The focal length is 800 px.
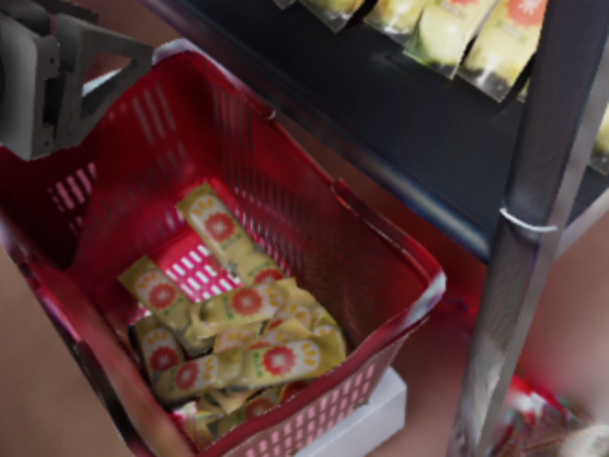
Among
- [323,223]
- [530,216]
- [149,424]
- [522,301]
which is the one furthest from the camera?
[323,223]

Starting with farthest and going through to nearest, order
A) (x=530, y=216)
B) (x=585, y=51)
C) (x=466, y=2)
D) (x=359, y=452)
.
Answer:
1. (x=359, y=452)
2. (x=466, y=2)
3. (x=530, y=216)
4. (x=585, y=51)

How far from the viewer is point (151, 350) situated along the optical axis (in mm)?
781

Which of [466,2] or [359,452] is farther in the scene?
[359,452]

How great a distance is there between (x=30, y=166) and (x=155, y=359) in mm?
215

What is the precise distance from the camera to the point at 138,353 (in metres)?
0.798

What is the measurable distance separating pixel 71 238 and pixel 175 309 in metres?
0.124

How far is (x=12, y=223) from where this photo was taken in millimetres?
705

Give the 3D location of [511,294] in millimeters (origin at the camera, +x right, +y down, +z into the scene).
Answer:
(121, 39, 466)

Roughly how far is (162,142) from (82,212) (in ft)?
0.342

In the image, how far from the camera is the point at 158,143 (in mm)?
795

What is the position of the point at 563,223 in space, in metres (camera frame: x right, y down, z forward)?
(0.138, -0.002, 0.427)

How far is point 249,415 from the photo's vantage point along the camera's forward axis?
73.4 centimetres

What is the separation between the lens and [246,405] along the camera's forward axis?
74.2 cm

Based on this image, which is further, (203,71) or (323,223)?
(203,71)

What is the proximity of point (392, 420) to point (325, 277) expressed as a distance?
0.179 metres

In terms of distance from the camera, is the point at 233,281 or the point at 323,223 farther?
the point at 233,281

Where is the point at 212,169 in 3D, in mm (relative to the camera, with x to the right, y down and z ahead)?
(-96, -61, 847)

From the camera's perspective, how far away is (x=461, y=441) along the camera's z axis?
27.24 inches

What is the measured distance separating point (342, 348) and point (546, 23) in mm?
446

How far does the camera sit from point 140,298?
821 millimetres

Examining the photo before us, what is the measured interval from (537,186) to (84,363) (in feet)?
1.125

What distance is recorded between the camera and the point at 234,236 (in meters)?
0.840
